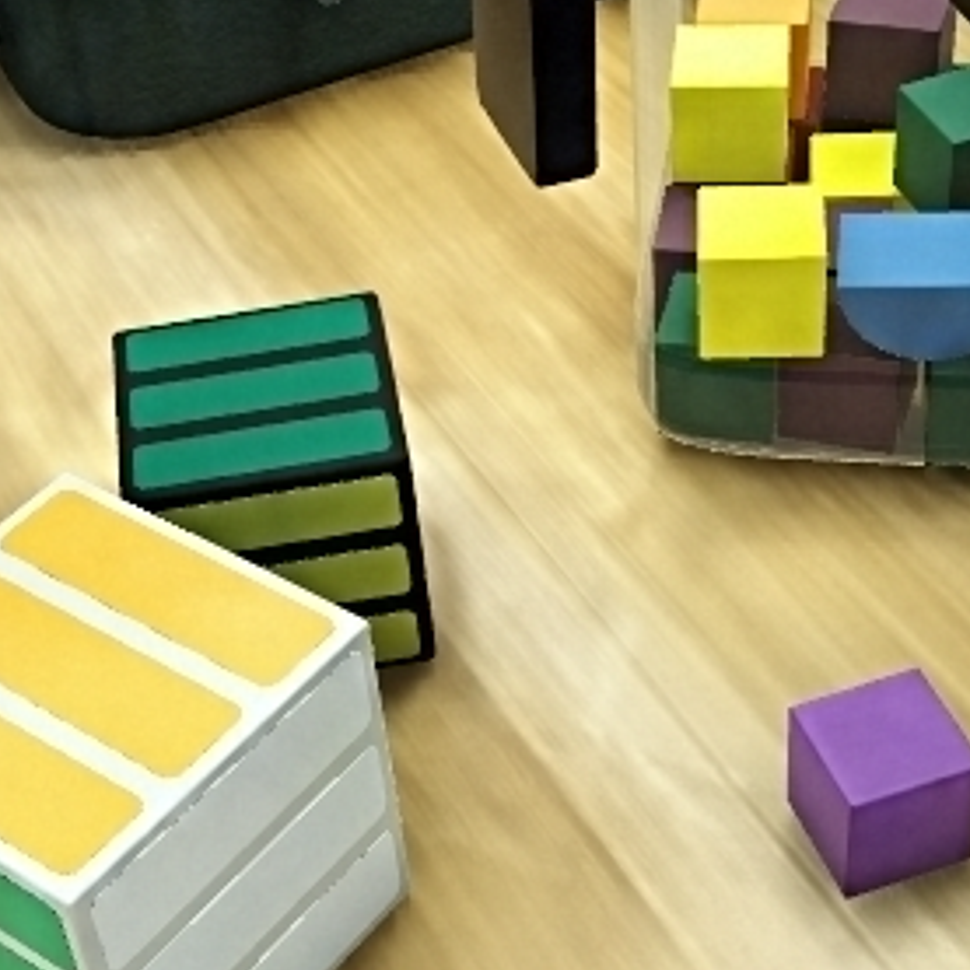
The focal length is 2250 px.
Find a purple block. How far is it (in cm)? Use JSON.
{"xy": [887, 807], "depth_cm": 38.3}
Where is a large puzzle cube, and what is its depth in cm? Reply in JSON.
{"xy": [26, 751], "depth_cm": 34.6}
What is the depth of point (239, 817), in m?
0.35
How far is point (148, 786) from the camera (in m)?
0.34
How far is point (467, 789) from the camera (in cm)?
42.5
